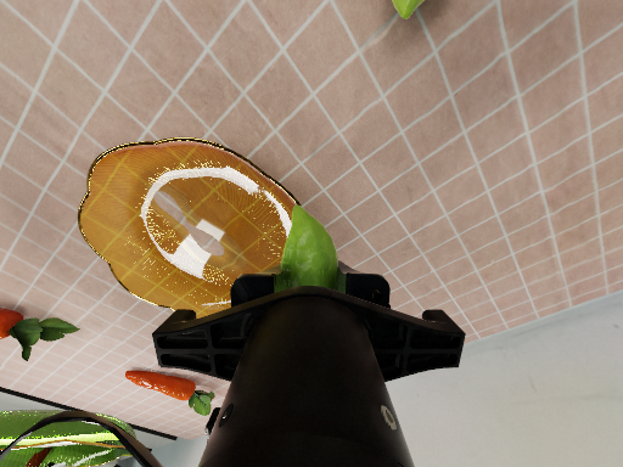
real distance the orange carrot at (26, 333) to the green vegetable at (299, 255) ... 51.0 centimetres
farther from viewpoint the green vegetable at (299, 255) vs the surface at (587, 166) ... The surface at (587, 166)
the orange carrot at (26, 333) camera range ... 34.4 centimetres
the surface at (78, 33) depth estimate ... 17.1 centimetres
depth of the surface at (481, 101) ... 19.7 centimetres
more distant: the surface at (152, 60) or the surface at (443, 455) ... The surface at (443, 455)
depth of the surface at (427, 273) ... 31.1 centimetres
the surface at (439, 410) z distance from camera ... 38.1 centimetres
